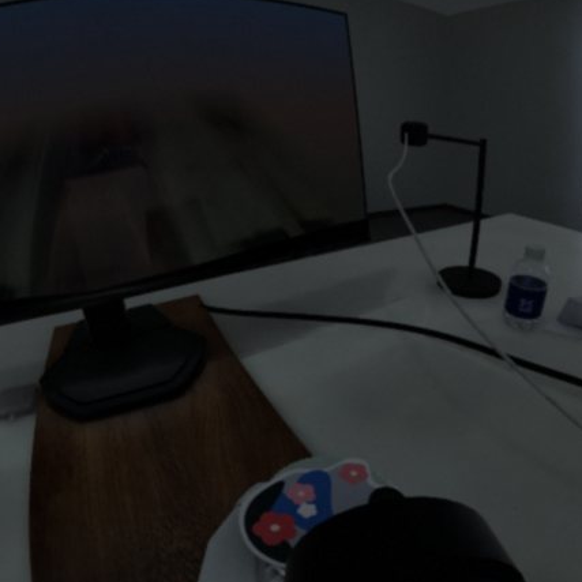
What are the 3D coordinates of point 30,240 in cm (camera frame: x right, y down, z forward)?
(-25.5, -3.8, 27.9)

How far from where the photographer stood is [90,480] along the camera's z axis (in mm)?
243

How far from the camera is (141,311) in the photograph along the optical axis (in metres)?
0.495

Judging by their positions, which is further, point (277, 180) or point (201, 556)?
point (277, 180)

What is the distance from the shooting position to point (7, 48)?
21.1 cm

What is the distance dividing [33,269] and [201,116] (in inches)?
9.18

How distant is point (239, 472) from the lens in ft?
0.870

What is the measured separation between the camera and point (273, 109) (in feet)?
1.203

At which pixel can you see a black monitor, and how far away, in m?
(15, 192), 0.260 m

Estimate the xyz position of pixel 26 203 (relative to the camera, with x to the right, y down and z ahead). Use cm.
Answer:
(-25.8, -7.2, 26.9)

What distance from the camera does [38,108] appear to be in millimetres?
249

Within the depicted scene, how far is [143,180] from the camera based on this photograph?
0.321 metres

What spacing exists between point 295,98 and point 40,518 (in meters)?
0.497

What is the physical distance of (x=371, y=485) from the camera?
2.78 inches

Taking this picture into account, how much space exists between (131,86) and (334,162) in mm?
260

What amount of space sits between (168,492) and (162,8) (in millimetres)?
458

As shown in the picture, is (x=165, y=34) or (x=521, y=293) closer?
(x=165, y=34)

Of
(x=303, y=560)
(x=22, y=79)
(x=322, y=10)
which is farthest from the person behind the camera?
(x=322, y=10)
